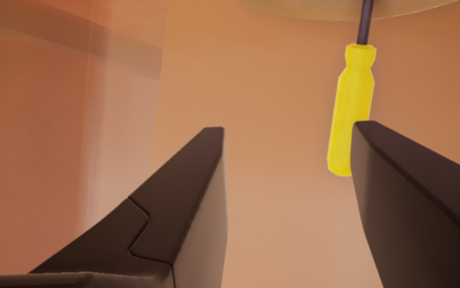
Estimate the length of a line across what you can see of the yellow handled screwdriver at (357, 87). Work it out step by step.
Real size: about 1.1 cm
Opposite edges: (337, 85), (373, 90)
Size in pixels = sqrt((373 - 337)^2 + (90 - 85)^2) = 36 px
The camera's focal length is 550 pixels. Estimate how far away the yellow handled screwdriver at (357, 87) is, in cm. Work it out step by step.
Distance from the camera = focal length * real size / size in pixels = 550 * 1.1 / 36 = 16.8 cm
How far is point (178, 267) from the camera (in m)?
0.06
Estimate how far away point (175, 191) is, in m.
0.08
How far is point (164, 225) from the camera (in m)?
0.07
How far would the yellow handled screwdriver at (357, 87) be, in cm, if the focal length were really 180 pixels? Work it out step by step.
Distance from the camera = focal length * real size / size in pixels = 180 * 1.1 / 36 = 5.5 cm
